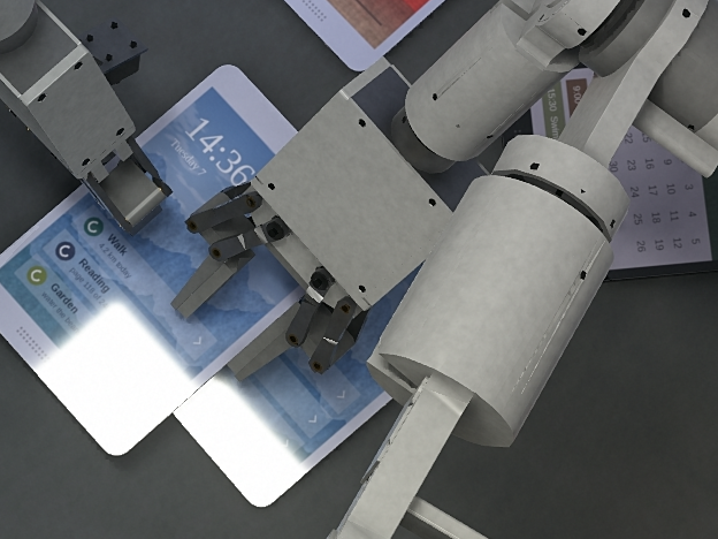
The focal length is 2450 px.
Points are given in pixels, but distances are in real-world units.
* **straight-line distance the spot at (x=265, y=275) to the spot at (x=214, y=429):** 0.09 m
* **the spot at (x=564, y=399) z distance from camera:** 1.39 m
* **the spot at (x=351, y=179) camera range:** 1.21 m
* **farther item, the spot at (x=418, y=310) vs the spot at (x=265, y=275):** The spot at (x=265, y=275)
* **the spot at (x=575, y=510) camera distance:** 1.38 m
